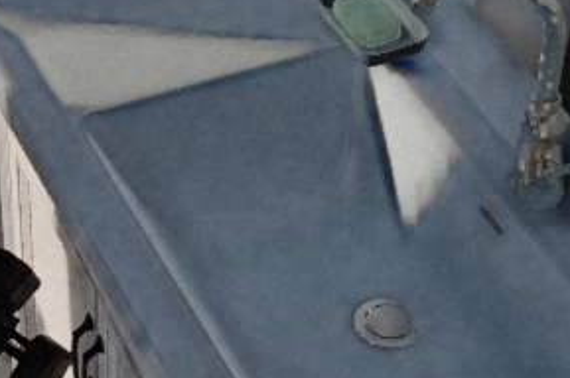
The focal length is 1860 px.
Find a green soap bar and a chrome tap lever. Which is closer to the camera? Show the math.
Green soap bar: pixel (373, 26), depth: about 204.1 cm
Chrome tap lever: pixel (541, 178), depth: about 180.0 cm
Depths: 180.0 < 204.1
Closer: chrome tap lever
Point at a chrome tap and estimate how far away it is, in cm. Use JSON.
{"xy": [551, 132], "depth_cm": 182.6}
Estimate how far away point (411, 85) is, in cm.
201.6
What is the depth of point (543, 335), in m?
1.83
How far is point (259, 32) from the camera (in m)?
2.08
